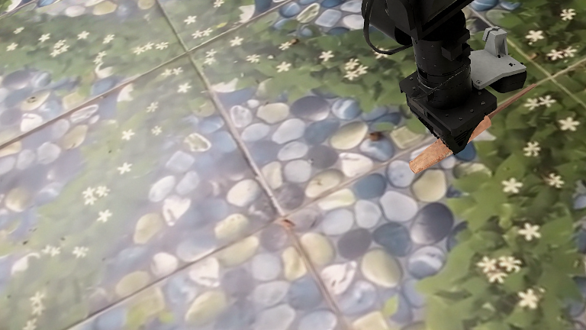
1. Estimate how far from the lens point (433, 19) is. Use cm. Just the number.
69.9
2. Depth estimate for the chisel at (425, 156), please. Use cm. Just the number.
85.6
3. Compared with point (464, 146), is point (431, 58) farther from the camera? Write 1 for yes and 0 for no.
0
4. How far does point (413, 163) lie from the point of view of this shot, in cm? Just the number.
85.6
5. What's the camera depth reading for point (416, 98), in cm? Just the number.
76.1
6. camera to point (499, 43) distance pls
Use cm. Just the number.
82.0
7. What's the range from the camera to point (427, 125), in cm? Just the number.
84.5
